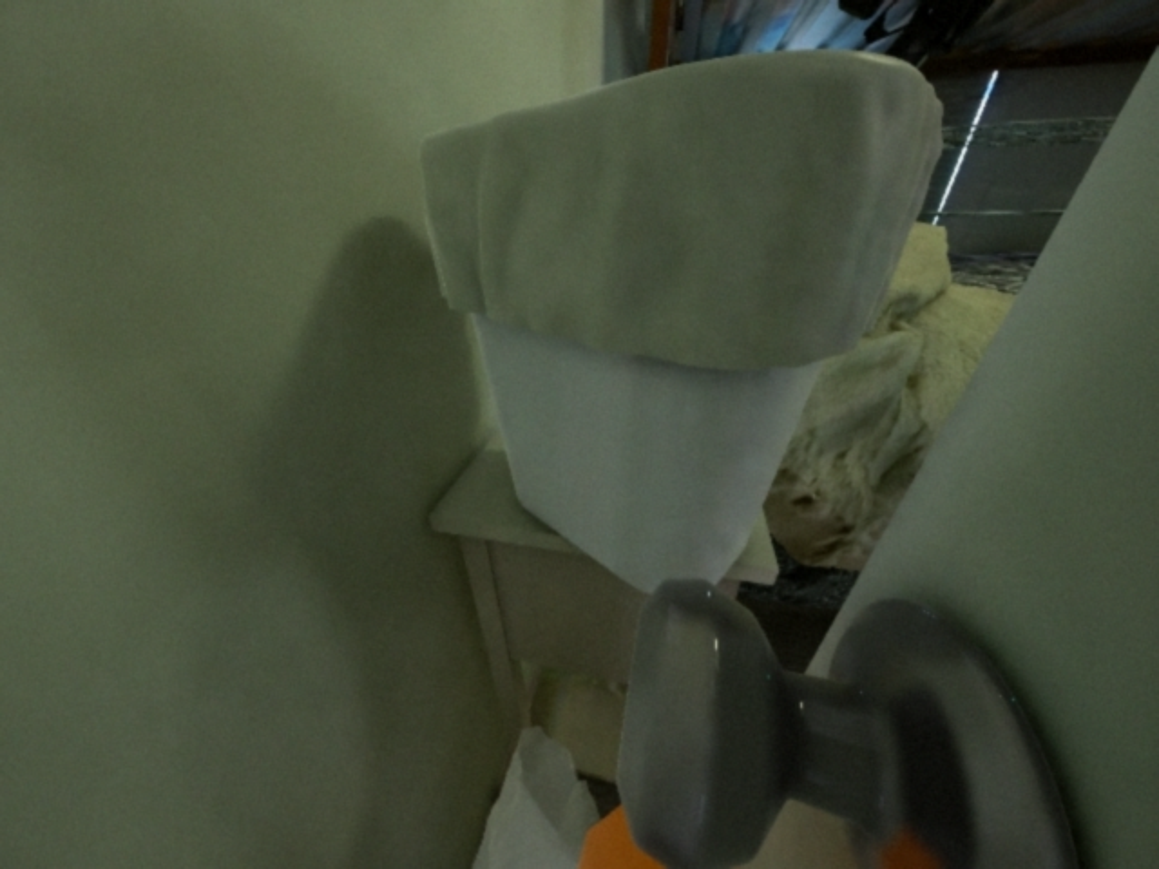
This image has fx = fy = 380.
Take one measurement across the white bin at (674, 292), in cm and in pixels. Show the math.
True size: about 21.3 cm
Edges: (656, 70), (771, 486)
Size in the image = sqrt((771 - 656)^2 + (486 - 70)^2) = 432 px
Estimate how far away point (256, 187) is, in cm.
18.6
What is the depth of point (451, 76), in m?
0.332
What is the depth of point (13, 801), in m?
0.130
